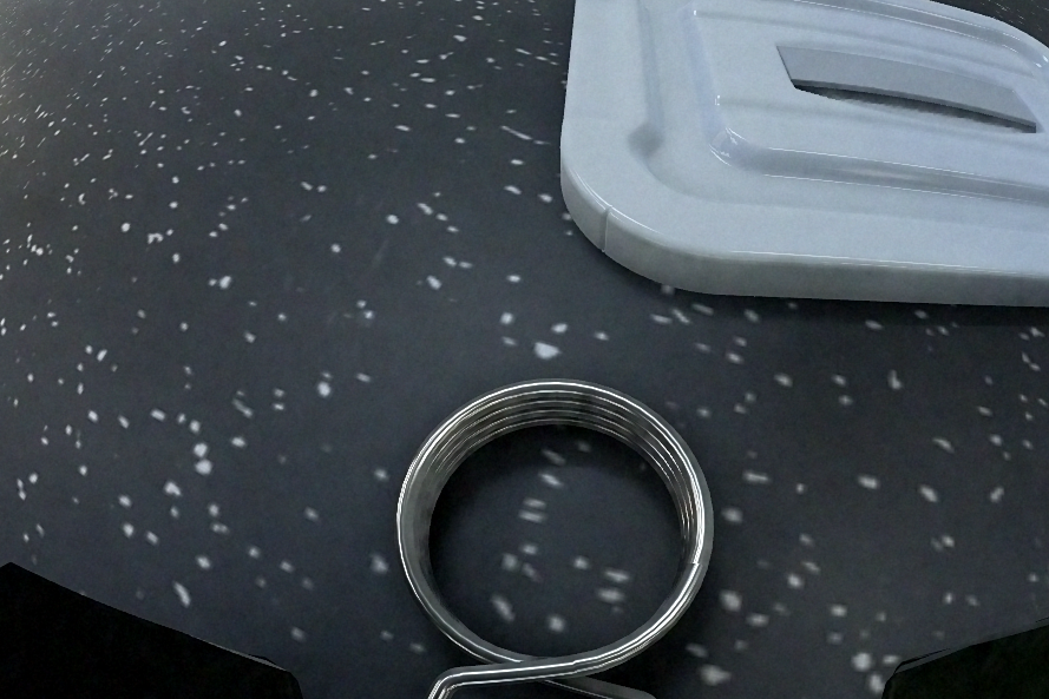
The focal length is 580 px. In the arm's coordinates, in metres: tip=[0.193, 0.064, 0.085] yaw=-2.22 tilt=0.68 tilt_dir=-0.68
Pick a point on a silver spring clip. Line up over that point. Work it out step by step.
Silver spring clip: pixel (472, 419)
Spot straight below the gripper: (582, 685)
Error right in the image ≈ -0.022 m
Error up in the image ≈ 0.051 m
Image right, in the arm's axes = (cos(yaw), sin(yaw)) = (cos(-2.22), sin(-2.22)) = (-0.605, -0.797)
Image up, in the arm's axes = (-sin(yaw), cos(yaw)) = (0.797, -0.605)
Move = error right × image right + error up × image up = -0.022 × (-0.605, -0.797) + 0.051 × (0.797, -0.605) = (0.054, -0.013) m
Target = tip + move = (0.193, 0.064) + (0.054, -0.013) = (0.247, 0.051) m
Distance to move = √(0.054² + (-0.013)²) = 0.056 m
Lined up before the move (within 0.02 m)? 0.056 ≥ 0.02, so no
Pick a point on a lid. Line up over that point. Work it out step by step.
Lid: pixel (962, 153)
Spot straight below the gripper: (582, 685)
Error right in the image ≈ 0.133 m
Error up in the image ≈ 0.145 m
Image right, in the arm's axes = (cos(yaw), sin(yaw)) = (cos(-2.22), sin(-2.22)) = (-0.605, -0.797)
Image up, in the arm's axes = (-sin(yaw), cos(yaw)) = (0.797, -0.605)
Move = error right × image right + error up × image up = 0.133 × (-0.605, -0.797) + 0.145 × (0.797, -0.605) = (0.035, -0.194) m
Target = tip + move = (0.193, 0.064) + (0.035, -0.194) = (0.228, -0.130) m
Distance to move = √(0.035² + (-0.194)²) = 0.197 m
Lined up before the move (within 0.02 m)? 0.197 ≥ 0.02, so no
